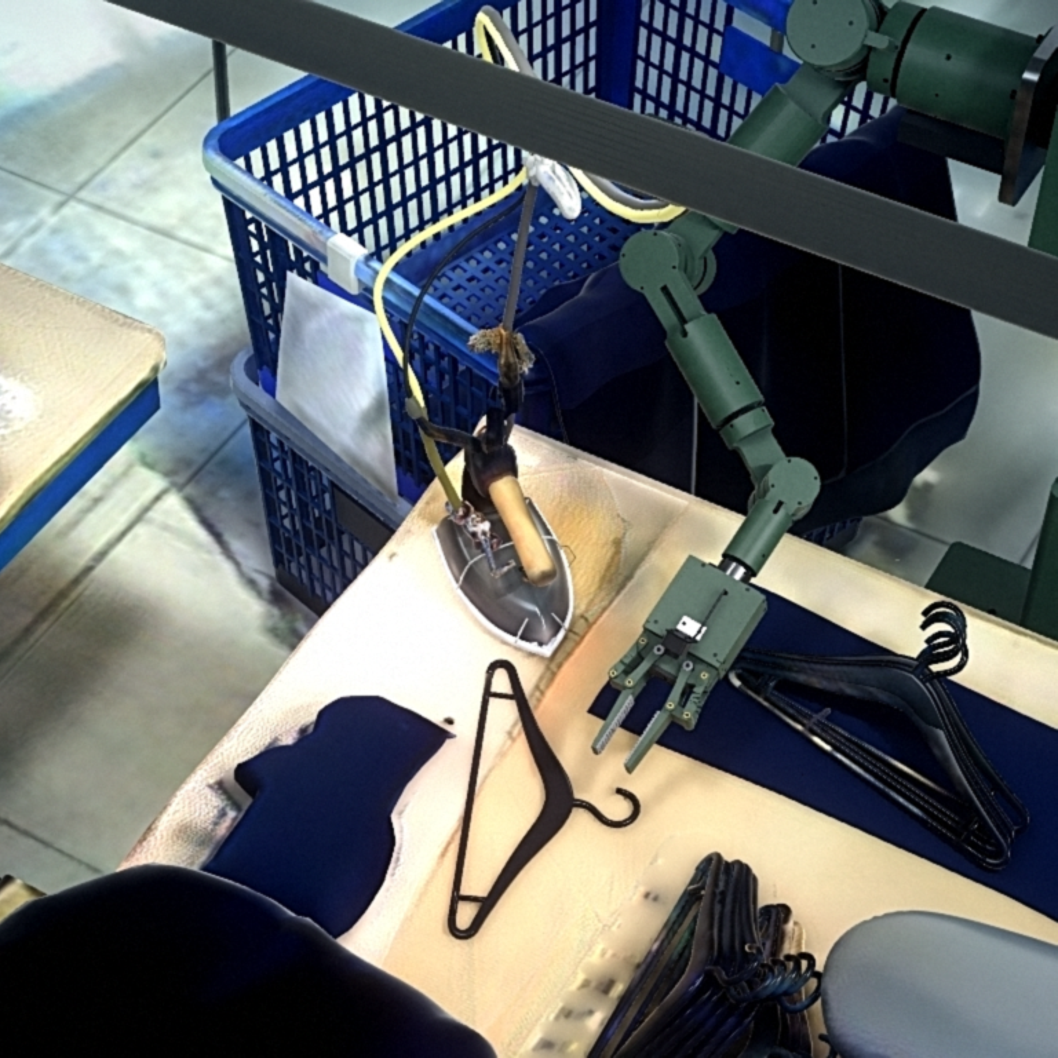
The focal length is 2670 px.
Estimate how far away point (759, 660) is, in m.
2.881
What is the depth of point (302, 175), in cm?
368.1
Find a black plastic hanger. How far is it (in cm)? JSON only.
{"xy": [533, 839], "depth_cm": 274.4}
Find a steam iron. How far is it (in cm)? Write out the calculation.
Pixel: (486, 557)
Edge pixels: (461, 479), (556, 647)
Size in the image = sqrt((556 - 461)^2 + (647 - 479)^2) = 193 px
Physical size ≈ 21.8 cm
Distance from the camera = focal length * physical size / size in the image = 2670 * 21.8 / 193 = 301.6 cm
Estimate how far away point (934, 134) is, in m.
2.769
